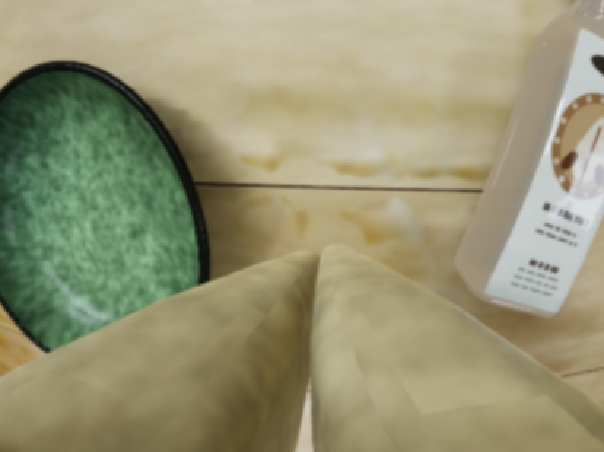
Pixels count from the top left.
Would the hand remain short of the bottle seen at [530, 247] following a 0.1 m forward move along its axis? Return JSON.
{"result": false}
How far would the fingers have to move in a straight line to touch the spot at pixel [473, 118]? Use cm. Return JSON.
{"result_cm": 14.5}
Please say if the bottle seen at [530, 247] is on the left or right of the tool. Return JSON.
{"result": "right"}
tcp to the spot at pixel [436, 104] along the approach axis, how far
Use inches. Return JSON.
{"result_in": 4.6}
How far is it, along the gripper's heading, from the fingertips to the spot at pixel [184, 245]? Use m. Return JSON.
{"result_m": 0.094}
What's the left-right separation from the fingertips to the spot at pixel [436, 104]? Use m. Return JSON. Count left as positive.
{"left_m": -0.058}
